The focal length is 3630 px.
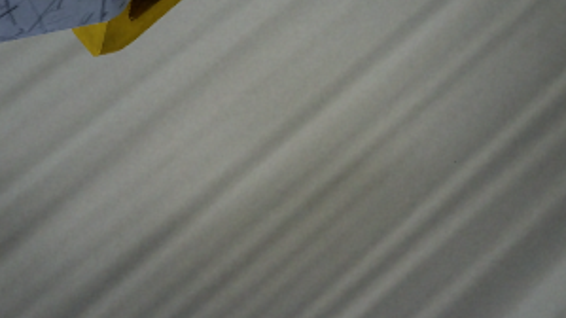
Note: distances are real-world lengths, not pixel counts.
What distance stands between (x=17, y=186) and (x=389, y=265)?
0.081m

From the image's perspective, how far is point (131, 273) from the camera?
2.460 feet

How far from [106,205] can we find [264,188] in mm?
34

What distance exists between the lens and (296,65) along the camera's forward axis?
81.1 centimetres

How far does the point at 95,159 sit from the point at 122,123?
0.014 metres

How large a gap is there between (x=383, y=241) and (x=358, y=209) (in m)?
0.012

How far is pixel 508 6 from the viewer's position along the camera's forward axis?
0.835 meters

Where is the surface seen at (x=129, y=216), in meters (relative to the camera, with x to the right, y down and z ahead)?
(-0.032, 0.012, 0.764)

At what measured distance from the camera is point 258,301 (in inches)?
29.35

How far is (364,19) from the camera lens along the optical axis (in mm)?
827

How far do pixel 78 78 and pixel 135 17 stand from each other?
8.52 inches

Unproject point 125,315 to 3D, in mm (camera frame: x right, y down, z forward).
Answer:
(-32, 32, 739)

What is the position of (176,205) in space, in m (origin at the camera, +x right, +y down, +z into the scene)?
(-0.022, 0.010, 0.769)

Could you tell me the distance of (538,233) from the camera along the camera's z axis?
0.770 m

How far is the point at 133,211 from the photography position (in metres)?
0.766

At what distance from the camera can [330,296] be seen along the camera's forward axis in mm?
748

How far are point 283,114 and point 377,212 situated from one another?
3.9cm

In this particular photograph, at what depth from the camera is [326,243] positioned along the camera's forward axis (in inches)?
30.01
